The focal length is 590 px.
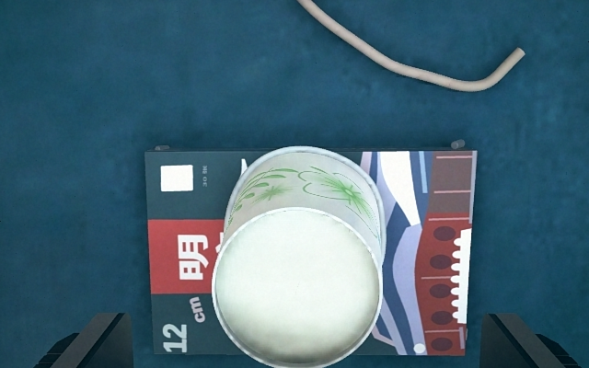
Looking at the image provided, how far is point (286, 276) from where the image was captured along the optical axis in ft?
0.60

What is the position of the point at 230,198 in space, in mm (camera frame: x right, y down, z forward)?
(-28, 6, 259)

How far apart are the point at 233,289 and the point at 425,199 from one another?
4.33 inches

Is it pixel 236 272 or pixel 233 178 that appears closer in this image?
pixel 236 272

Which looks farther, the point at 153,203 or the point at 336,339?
the point at 153,203

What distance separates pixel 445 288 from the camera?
0.27 m

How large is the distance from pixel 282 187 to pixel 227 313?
4.6cm

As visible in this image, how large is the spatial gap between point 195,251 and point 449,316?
119 mm

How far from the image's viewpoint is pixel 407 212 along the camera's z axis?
0.856 ft

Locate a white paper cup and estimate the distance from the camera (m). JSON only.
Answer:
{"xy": [282, 242], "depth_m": 0.182}

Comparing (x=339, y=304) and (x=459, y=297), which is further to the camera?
(x=459, y=297)

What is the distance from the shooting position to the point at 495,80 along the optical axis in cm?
26.2

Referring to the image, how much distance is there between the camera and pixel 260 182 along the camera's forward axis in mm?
220

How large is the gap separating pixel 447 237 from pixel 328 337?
9.8cm

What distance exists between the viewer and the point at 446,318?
269mm

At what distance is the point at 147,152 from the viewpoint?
0.845 ft

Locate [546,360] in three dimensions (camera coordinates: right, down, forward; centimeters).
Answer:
(4.9, 3.4, 11.5)

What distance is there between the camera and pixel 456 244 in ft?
0.86
